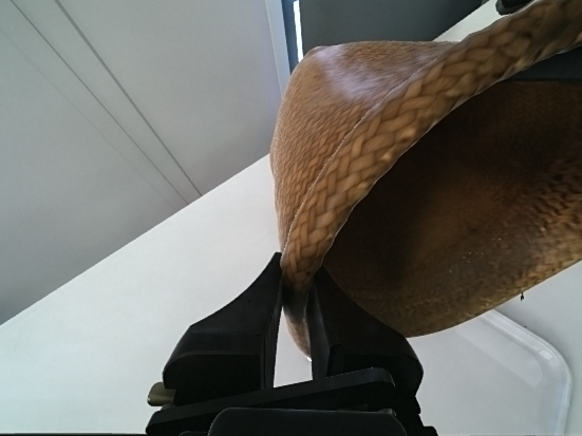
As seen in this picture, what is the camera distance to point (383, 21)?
114.7 centimetres

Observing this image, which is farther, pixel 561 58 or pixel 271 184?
pixel 271 184

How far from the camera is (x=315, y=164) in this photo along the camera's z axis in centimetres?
8.9

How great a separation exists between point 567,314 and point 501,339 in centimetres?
9.8

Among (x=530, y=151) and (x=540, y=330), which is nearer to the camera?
(x=530, y=151)

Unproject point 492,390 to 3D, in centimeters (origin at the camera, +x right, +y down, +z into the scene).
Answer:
(22.4, 18.9, 23.0)

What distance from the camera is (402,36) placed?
1347 millimetres

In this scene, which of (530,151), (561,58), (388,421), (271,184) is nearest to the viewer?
(388,421)

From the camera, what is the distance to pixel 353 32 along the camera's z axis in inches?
40.89

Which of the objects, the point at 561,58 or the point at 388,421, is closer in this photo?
the point at 388,421

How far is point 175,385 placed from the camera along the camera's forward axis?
2.02 inches

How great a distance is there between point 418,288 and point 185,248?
371 mm

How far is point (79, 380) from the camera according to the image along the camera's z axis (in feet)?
1.003

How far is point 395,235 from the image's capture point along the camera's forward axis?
0.883 feet

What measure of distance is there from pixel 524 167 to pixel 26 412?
2.048 feet

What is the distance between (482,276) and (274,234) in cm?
28.6

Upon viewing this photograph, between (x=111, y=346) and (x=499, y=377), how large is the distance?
498 mm

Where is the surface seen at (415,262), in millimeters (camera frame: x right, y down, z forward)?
(148, 51, 244)

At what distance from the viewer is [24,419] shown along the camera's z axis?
29.1 centimetres

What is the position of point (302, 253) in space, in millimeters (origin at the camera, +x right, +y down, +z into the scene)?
(5, 12, 75)

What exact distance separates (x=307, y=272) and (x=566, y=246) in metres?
0.234

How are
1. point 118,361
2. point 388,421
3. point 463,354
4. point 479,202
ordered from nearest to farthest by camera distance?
point 388,421
point 479,202
point 463,354
point 118,361

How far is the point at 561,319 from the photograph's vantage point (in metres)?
0.255
